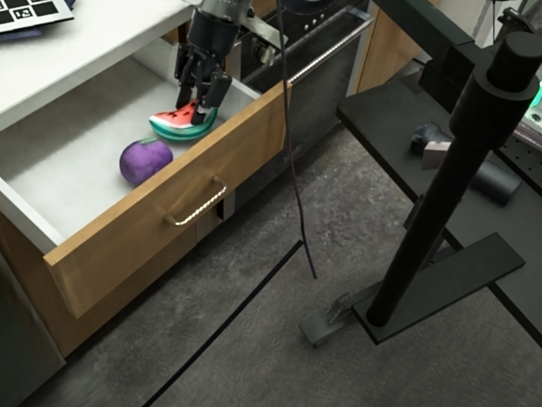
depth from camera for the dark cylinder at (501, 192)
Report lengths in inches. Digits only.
31.1
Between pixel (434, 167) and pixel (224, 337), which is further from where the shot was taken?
pixel (224, 337)
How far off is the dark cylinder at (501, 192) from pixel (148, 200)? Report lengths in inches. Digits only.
19.5
